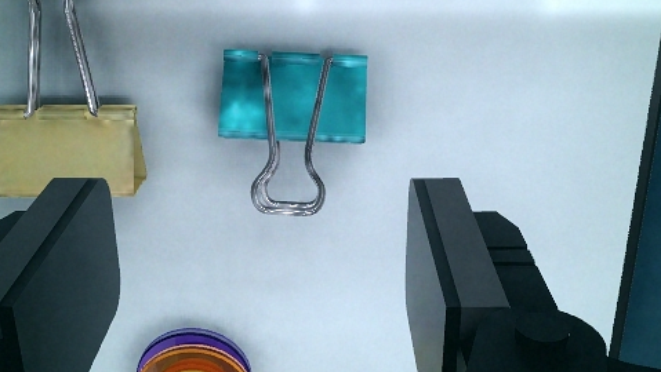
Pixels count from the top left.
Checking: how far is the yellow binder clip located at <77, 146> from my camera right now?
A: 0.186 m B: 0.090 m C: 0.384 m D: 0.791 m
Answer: A
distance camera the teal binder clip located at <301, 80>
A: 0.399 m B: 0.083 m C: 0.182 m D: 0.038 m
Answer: C
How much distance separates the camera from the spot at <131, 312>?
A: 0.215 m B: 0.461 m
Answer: A
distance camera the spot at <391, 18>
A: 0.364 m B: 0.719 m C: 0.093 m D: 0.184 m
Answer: D
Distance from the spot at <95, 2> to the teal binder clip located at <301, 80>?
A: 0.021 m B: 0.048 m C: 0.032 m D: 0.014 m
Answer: B
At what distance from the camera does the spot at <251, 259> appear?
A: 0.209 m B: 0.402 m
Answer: A
